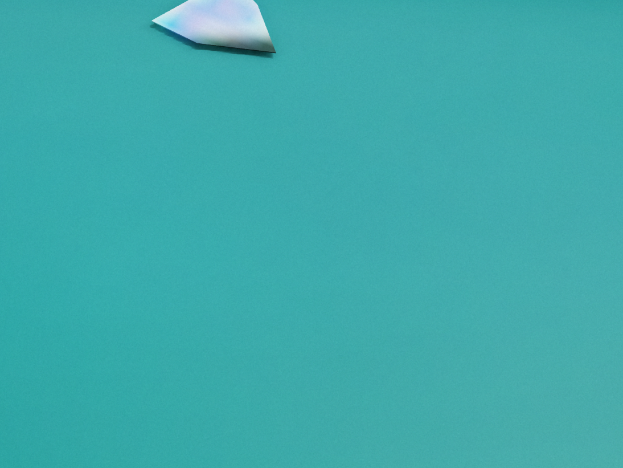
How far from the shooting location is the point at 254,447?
342 mm

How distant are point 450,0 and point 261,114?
63mm

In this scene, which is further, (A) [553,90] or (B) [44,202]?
(A) [553,90]

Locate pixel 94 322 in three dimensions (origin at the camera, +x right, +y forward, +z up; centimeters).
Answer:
(-4.6, 35.9, -1.9)

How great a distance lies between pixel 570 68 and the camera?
1.357 ft

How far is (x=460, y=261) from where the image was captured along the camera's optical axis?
37.4 cm

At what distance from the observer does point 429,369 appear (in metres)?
0.36

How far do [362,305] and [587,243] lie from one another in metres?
0.05

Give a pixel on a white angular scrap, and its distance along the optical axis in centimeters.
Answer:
[220,13], 41.7 centimeters

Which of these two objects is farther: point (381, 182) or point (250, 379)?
point (381, 182)

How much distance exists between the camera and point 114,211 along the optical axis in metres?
0.38

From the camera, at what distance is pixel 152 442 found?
0.34m

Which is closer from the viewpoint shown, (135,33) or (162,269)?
(162,269)

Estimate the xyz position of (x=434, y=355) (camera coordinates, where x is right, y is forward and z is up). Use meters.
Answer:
(0.026, 0.358, -0.026)

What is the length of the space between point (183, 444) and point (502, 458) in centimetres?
6.4

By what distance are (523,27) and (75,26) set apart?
0.362ft

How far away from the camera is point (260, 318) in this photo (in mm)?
362

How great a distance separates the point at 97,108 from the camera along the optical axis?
39.7cm
